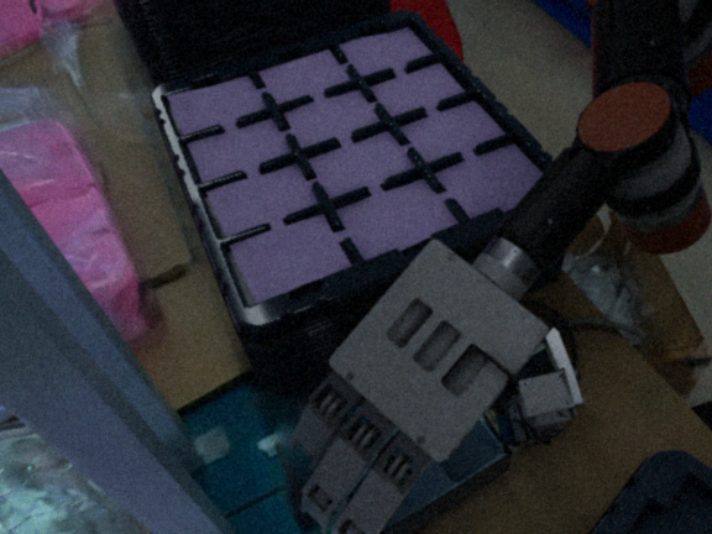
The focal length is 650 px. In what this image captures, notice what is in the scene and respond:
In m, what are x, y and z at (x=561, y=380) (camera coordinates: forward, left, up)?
(0.399, -0.128, -0.070)

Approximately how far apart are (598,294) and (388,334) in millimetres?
769

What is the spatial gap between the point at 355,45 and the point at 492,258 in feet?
1.519

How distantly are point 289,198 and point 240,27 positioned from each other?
32.1cm

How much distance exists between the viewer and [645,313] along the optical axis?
107.9 centimetres

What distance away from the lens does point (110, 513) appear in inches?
21.03

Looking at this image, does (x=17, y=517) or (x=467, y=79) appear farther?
(x=467, y=79)

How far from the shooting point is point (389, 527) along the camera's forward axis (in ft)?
1.676

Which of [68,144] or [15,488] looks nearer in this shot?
[15,488]

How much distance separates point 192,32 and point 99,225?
0.935ft

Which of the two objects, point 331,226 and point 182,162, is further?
point 182,162

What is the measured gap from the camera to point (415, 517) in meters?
0.521

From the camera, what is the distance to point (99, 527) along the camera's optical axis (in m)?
0.527

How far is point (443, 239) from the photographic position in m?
0.590

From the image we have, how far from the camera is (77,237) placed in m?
0.697

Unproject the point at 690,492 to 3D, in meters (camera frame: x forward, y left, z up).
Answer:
(0.464, -0.245, -0.165)

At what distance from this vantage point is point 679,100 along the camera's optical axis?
1.595 feet
